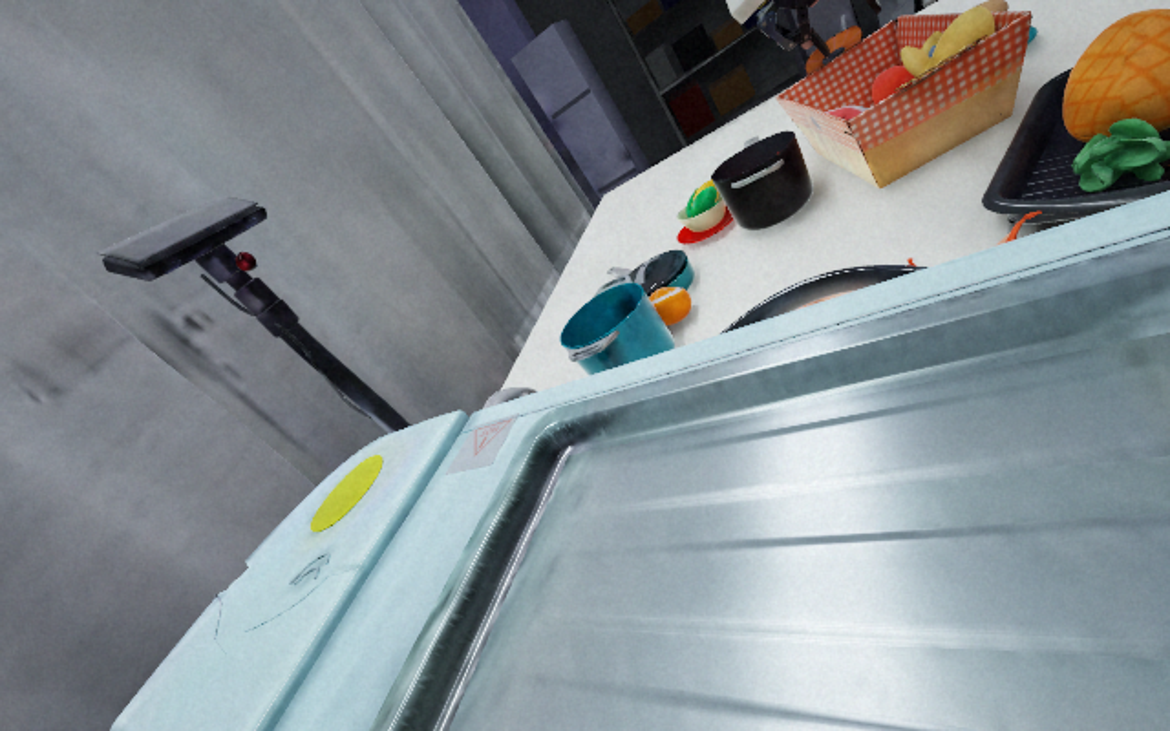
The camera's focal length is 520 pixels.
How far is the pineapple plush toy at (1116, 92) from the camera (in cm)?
42.8
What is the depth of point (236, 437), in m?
0.606
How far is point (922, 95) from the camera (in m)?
0.534
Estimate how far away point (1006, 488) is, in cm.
11.0
